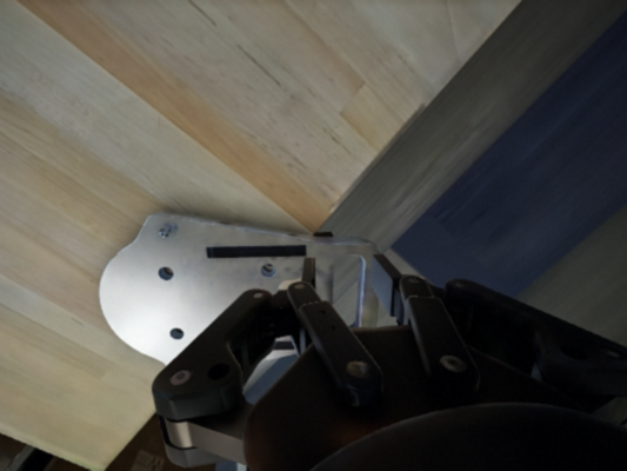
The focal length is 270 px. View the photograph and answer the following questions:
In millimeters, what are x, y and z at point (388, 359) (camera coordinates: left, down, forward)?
(-22, 37, 82)

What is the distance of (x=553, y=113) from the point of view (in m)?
1.005

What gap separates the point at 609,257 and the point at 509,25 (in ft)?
3.424

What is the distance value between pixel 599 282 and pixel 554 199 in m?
0.488

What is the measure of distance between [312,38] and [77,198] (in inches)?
10.24

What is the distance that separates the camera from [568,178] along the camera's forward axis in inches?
42.88

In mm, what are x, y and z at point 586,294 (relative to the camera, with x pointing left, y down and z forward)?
(-1211, 265, 1276)

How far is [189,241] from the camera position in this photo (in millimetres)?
247

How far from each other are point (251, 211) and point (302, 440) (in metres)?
0.226

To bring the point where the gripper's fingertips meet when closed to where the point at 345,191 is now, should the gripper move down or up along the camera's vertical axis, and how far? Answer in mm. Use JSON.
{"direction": "up", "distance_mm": 65}

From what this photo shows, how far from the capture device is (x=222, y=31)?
0.217 metres

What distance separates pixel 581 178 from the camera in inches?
43.10

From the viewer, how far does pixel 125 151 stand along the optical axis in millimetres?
236

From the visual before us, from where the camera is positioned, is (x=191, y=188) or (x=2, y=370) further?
(x=2, y=370)

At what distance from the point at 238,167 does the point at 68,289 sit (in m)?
0.225

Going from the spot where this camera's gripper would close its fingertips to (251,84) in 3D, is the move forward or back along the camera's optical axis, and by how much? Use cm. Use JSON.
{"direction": "forward", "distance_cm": 5.8}

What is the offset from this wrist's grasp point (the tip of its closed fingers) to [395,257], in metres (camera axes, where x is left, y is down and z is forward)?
(-0.312, 0.067, 0.949)

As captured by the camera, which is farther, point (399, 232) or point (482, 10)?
point (399, 232)

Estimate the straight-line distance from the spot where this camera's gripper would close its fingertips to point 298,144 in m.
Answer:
0.136

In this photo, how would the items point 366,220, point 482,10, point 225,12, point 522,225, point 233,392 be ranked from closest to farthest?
point 233,392
point 225,12
point 482,10
point 366,220
point 522,225

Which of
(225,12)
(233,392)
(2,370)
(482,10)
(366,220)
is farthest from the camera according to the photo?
(366,220)

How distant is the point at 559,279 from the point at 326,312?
1564mm

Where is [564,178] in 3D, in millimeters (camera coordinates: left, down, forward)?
(-952, -218, 1087)

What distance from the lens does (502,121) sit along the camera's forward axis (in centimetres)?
99.7

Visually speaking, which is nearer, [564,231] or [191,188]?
[191,188]

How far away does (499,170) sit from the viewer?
3.447ft

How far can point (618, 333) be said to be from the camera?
1.367 meters
